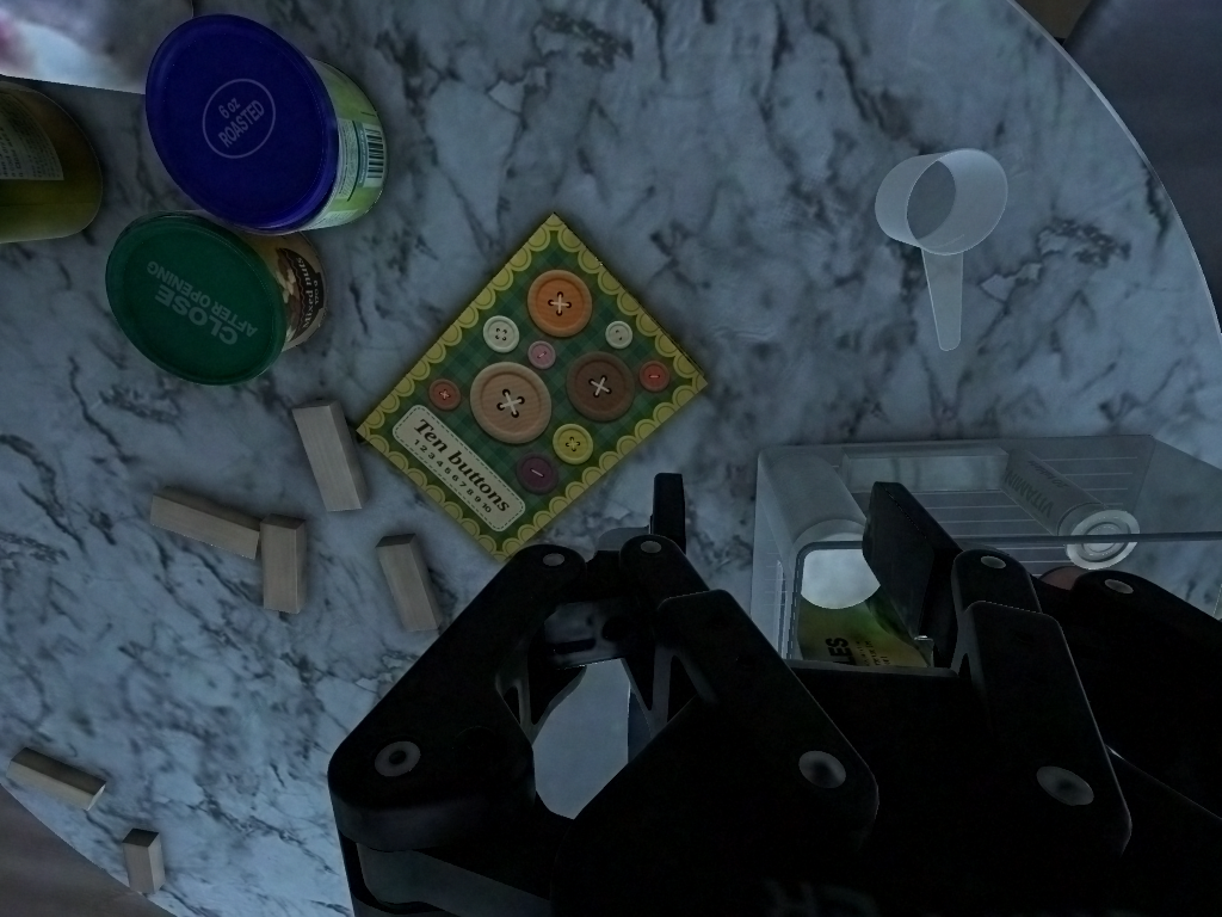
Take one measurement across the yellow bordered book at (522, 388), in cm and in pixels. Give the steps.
Real span ≈ 13.1 cm
Endpoints: (454, 320), (606, 472)
Span in pixels = √((606 − 454)² + (472 − 320)²) = 215 px
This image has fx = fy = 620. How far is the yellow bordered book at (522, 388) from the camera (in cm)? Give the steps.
Distance from the camera = focal length × real span / span in pixels = 620 × 13.1 / 215 = 37.8 cm
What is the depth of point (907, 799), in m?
0.071
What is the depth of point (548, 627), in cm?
11.3
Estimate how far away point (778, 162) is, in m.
0.338
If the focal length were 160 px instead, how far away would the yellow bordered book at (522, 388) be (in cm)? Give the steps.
Distance from the camera = focal length × real span / span in pixels = 160 × 13.1 / 215 = 9.7 cm
